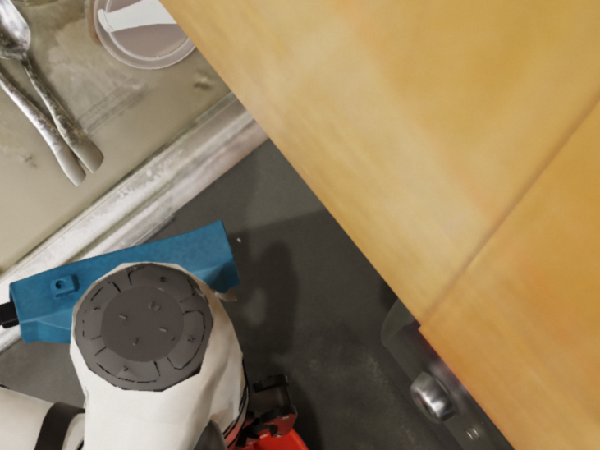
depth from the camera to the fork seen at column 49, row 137 4.7 ft
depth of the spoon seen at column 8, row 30 4.8 ft
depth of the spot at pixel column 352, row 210 2.5 ft
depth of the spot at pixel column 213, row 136 4.3 ft
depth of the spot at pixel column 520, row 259 1.6 ft
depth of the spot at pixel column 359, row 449 4.2 ft
